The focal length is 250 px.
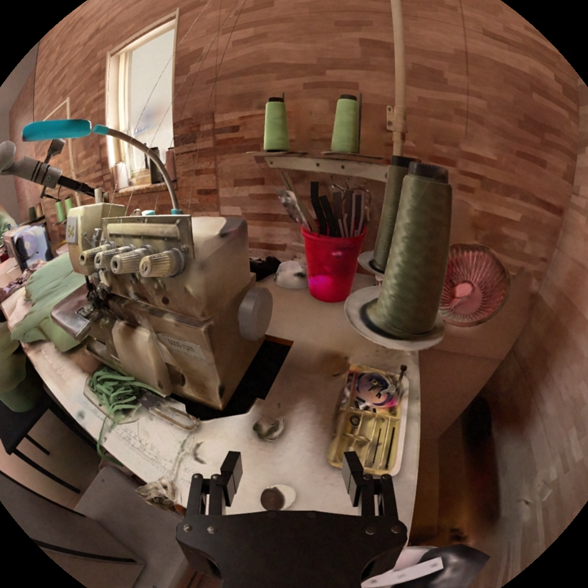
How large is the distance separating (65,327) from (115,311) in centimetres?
9.5

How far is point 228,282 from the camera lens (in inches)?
9.46

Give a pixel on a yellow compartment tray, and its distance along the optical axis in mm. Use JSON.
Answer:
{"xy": [387, 428], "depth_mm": 240}

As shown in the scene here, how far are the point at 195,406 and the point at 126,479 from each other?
22.46 inches

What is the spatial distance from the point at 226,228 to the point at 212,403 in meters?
0.202

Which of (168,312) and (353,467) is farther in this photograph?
(168,312)

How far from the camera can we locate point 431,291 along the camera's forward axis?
0.214 meters

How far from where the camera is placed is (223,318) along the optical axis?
9.65 inches

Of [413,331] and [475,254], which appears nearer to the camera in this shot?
[413,331]

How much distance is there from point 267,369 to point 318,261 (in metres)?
0.199

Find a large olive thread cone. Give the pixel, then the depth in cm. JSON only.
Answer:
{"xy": [413, 291], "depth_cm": 22.1}

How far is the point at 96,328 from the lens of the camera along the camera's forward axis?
27.2 centimetres

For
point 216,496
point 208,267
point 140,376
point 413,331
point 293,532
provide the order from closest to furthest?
point 293,532 < point 216,496 < point 208,267 < point 413,331 < point 140,376

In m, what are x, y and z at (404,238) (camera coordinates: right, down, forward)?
(0.104, -0.052, 0.212)

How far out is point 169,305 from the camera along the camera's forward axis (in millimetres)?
221

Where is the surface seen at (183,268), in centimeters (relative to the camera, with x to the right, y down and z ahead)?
(-9.3, -2.2, 19.4)

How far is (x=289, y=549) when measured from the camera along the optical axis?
5.3 centimetres

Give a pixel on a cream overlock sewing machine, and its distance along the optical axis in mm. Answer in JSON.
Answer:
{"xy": [228, 327], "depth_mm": 261}

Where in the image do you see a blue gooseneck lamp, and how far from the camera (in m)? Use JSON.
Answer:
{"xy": [72, 125], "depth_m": 0.128}

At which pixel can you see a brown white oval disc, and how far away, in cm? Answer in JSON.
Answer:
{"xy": [282, 498], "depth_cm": 18.2}

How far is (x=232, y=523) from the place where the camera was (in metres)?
0.065

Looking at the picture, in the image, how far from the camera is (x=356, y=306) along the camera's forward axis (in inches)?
11.01
